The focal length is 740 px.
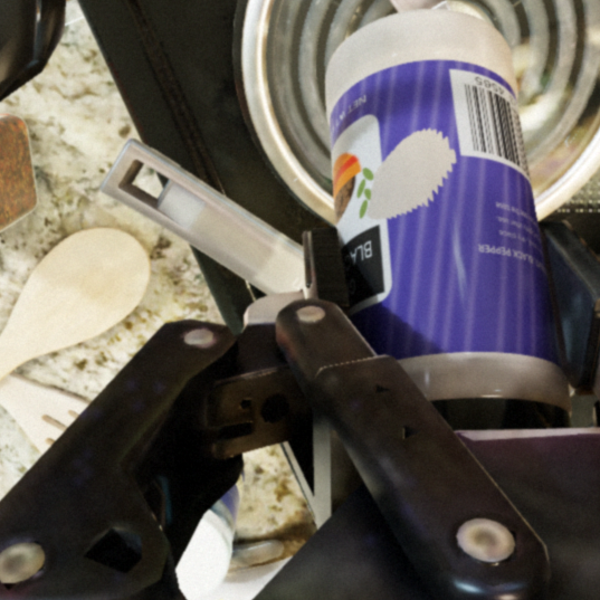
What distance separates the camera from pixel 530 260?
145mm

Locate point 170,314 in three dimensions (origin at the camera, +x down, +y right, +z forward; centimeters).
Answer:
(0.9, -8.0, 45.8)

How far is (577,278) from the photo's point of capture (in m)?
0.138

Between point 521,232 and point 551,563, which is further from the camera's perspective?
point 521,232

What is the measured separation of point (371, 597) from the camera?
0.076m

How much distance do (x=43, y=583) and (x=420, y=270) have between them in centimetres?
8.7

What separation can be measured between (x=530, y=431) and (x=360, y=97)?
3.50 inches

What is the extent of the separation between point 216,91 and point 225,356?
0.261 m

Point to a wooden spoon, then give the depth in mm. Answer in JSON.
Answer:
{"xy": [47, 314], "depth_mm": 449}

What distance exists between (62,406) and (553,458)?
426mm

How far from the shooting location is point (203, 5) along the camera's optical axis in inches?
13.30

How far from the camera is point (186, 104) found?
0.354m

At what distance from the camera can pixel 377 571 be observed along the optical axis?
7.9 centimetres

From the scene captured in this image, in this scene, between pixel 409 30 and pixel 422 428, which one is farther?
pixel 409 30

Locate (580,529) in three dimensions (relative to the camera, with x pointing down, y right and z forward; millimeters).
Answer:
(26, 32, 84)

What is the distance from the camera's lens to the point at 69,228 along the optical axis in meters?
0.440

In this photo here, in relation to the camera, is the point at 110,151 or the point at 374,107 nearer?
the point at 374,107

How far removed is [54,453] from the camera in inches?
3.69

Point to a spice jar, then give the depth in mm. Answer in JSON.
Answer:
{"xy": [456, 232], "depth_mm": 141}
